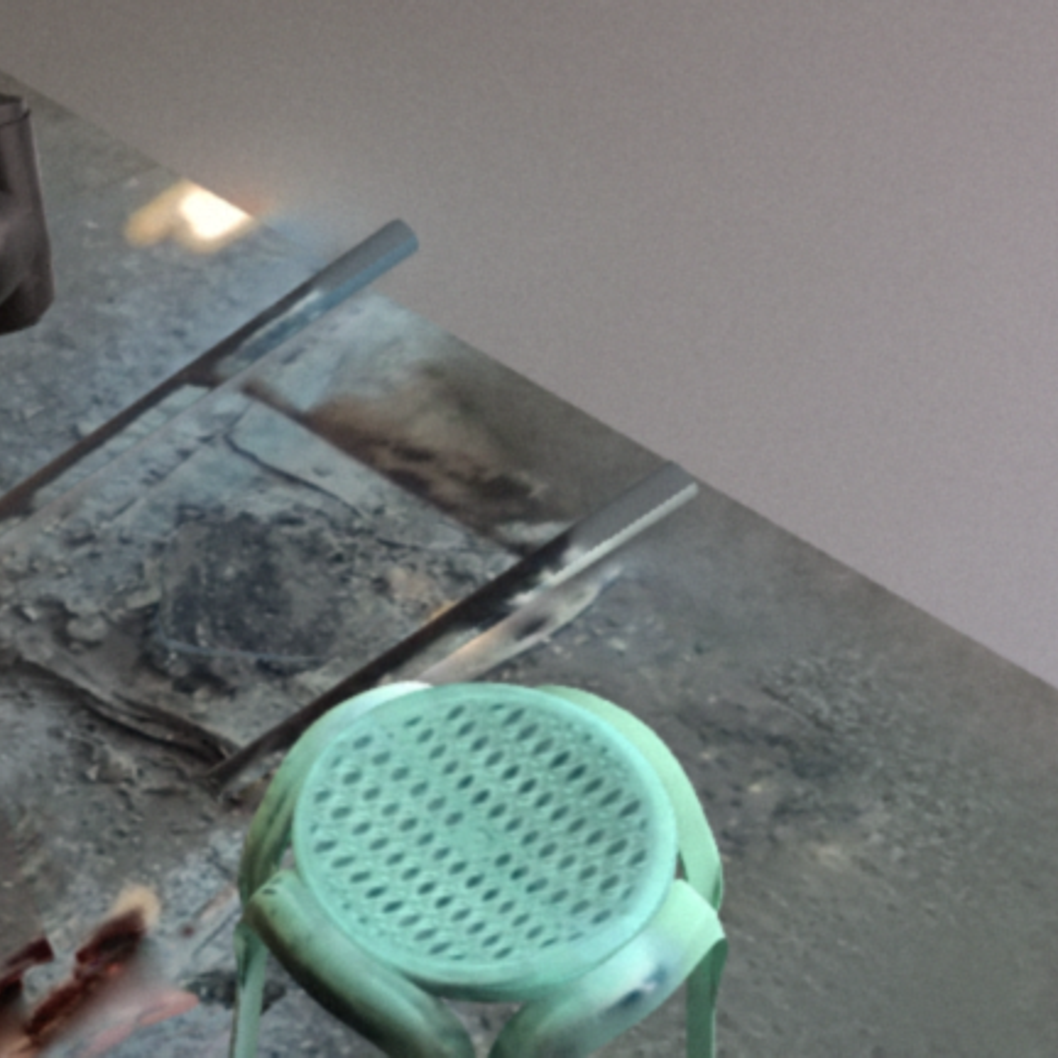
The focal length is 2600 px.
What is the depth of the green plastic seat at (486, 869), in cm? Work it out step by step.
Actual size ≈ 35.4 cm
Edges: (237, 869), (721, 869)
Size in pixels = 721 − 237 = 484 px
Depth = focal length × actual size ÷ size in pixels = 2600 × 35.4 ÷ 484 = 190.2 cm
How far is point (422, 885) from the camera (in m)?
1.815
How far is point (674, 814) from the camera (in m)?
1.865
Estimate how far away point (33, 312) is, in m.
1.421
